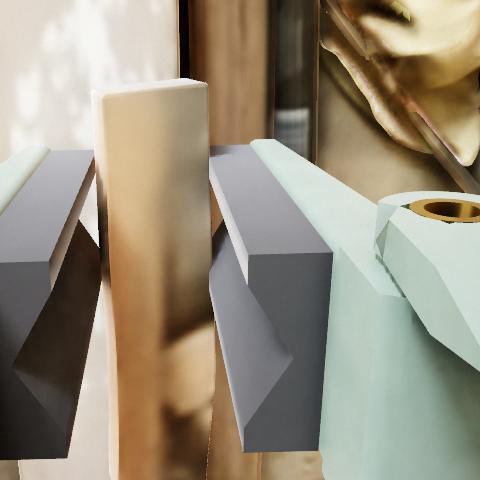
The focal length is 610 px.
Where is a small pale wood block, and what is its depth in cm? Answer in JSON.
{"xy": [175, 368], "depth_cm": 10.1}
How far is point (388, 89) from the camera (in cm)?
17.4
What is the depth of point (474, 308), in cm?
3.2
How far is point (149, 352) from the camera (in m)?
0.099
